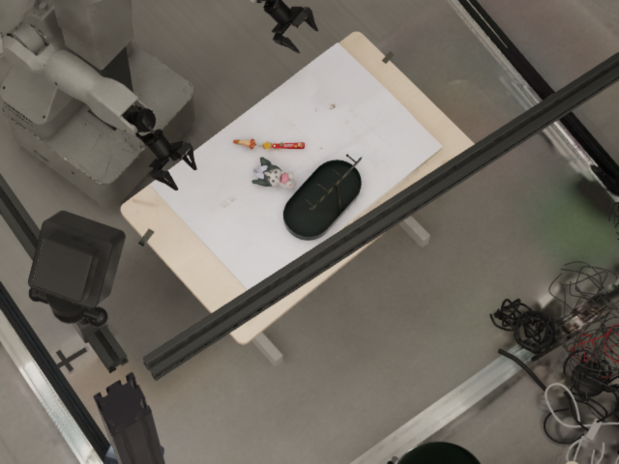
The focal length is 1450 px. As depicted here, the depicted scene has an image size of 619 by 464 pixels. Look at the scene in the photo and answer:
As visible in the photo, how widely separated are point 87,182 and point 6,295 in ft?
3.610

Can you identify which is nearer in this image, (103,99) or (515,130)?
(515,130)

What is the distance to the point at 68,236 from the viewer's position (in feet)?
7.852

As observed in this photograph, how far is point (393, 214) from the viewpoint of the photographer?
2725mm

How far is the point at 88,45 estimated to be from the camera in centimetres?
445.9

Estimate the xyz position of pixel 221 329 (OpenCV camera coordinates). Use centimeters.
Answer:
(-15.8, 17.6, 262.0)

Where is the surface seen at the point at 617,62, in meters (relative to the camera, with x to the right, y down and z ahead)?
(0.613, -0.338, 2.888)

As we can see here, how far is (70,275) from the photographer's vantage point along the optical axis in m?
2.371

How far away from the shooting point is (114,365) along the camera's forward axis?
8.541 feet

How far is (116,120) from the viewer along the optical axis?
411.2 cm

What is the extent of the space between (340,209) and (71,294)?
214.1 cm

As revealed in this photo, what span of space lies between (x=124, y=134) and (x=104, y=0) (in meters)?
0.779

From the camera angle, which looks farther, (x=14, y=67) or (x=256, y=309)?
(x=14, y=67)

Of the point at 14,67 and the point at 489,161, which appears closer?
the point at 489,161

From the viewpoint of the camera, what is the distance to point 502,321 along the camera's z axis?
4985mm

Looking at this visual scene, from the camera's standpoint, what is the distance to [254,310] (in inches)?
104.05

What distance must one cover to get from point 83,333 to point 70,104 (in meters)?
2.469
